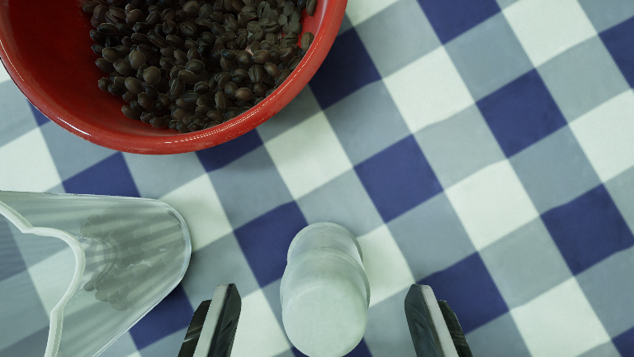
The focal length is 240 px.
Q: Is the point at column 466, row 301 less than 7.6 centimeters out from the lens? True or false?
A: false
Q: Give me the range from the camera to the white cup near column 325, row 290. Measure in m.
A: around 0.081 meters
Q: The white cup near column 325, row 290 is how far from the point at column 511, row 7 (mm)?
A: around 204 millimeters
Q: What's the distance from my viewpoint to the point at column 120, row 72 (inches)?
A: around 5.1 inches
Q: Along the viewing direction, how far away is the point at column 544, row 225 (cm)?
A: around 14.8 centimeters
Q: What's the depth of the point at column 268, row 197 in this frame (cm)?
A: around 15.4 centimeters
